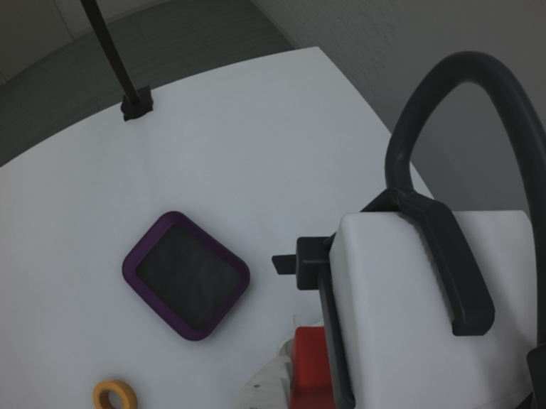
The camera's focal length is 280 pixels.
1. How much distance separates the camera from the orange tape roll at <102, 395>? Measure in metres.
around 0.179 m
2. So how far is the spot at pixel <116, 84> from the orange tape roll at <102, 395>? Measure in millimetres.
around 1788 mm
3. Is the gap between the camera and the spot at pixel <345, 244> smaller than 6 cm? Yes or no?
yes
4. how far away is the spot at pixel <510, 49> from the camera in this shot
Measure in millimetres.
around 390 mm
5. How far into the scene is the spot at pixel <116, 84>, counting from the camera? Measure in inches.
around 57.0 in
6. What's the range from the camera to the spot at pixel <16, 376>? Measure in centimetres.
around 18.0 cm
